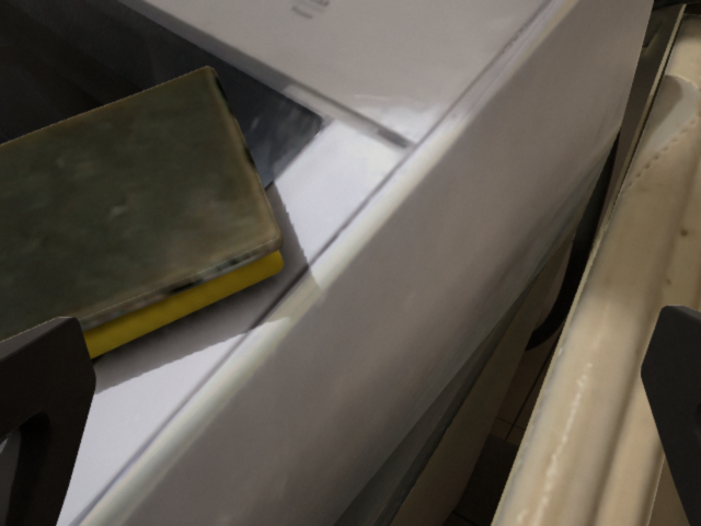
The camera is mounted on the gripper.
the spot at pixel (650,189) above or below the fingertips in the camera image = above
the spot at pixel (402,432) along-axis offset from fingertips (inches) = 5.7
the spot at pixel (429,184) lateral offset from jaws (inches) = right by 1.0
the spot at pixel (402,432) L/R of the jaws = right
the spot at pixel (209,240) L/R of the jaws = left
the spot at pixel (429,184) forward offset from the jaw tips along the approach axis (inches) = 4.6
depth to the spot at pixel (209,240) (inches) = 6.6
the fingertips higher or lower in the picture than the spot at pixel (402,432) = higher
